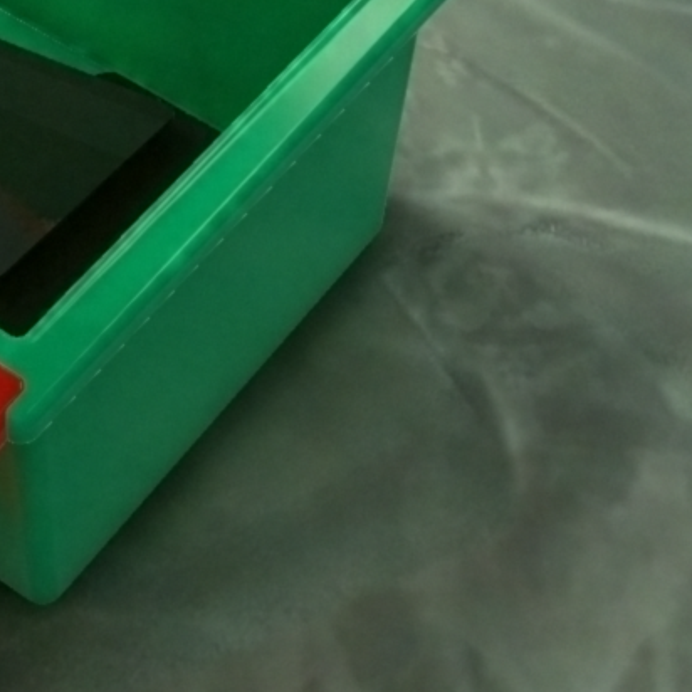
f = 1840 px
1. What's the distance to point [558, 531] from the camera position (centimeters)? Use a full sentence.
In this image, the depth of point [558, 531] is roughly 34.0 centimeters.
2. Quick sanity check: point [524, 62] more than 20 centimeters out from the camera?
yes
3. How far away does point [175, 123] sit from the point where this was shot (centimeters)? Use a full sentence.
The picture puts point [175, 123] at a depth of 36.2 centimeters.
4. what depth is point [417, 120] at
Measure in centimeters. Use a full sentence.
From where the picture was taken, point [417, 120] is about 39.5 centimeters away.
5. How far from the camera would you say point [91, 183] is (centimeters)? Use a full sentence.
In camera coordinates, point [91, 183] has a depth of 34.3 centimeters.
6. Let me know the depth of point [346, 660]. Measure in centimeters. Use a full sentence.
Looking through the camera, point [346, 660] is about 32.1 centimeters away.
